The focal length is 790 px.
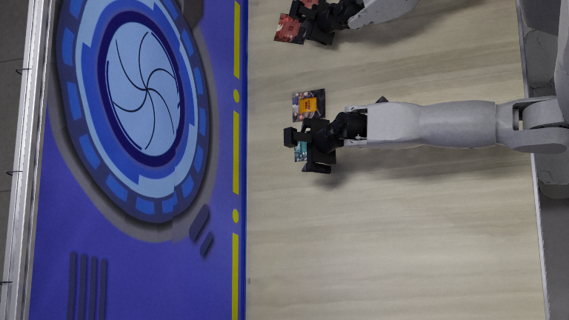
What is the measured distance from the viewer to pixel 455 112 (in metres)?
1.688

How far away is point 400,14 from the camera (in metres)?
1.894

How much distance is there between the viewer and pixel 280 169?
6.750ft

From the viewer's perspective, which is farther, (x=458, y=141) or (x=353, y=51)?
(x=353, y=51)

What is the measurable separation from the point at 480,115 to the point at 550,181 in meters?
0.740

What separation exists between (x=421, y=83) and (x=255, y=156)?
1.549 feet

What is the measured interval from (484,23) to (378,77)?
0.956 ft

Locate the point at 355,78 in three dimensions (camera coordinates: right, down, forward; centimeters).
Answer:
(18.5, -21.0, 204.5)

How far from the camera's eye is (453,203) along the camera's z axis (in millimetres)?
1869

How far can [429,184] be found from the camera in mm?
1902

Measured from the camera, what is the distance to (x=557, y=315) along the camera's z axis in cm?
242.2

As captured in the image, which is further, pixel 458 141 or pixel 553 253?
pixel 553 253

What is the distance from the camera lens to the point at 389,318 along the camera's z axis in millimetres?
1855

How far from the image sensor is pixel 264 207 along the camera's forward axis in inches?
80.58

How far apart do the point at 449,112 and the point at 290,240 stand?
548mm

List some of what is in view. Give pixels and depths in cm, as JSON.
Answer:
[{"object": "packet", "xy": [316, 98], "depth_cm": 206.5}]

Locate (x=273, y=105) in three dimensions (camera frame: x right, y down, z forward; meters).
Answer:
(-0.031, -0.146, 2.114)

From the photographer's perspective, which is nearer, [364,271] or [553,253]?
[364,271]
